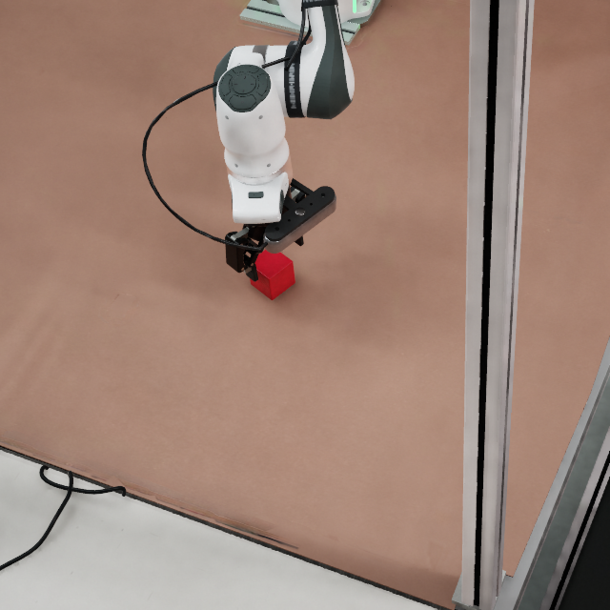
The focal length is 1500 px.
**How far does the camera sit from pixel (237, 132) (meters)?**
around 1.94 metres

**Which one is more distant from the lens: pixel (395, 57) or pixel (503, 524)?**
pixel (395, 57)

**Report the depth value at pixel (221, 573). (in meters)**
around 1.93 metres

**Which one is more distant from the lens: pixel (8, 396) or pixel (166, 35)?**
pixel (166, 35)

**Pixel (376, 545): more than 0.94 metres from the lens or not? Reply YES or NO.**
YES

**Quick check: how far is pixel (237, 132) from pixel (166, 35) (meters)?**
around 0.73 metres

